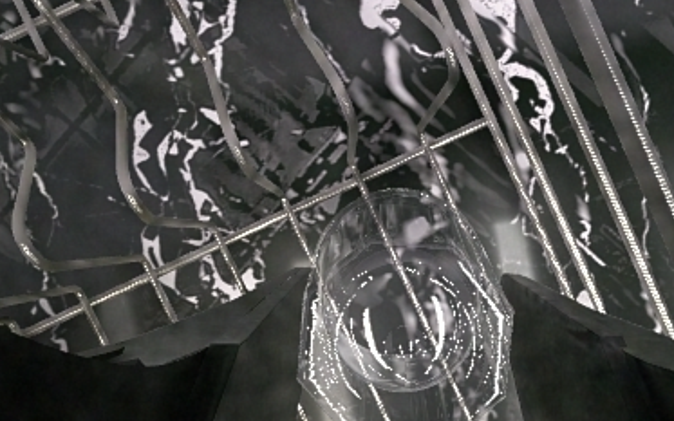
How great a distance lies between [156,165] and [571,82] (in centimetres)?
19.1

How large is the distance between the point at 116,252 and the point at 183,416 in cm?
20.2

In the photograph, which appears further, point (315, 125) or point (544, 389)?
point (315, 125)

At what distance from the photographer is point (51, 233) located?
252 millimetres

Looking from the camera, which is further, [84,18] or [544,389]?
[84,18]

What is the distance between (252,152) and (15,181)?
10.9 cm

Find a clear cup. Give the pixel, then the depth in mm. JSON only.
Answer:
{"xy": [447, 329], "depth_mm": 109}

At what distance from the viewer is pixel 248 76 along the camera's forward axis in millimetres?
235

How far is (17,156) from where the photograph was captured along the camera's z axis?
25.1cm

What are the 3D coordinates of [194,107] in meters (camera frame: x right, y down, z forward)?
(-0.063, -0.047, 0.239)

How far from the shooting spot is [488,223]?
0.743 feet

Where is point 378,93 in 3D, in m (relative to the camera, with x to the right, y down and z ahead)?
(0.019, -0.053, 0.228)

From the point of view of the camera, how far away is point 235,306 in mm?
95

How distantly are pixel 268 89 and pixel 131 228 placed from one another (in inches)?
3.52

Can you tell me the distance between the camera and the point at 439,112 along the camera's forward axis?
225 mm

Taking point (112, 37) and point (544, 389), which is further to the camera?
point (112, 37)

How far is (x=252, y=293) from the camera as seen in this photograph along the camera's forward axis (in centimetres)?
10.4

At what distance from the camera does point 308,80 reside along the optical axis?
0.232 m
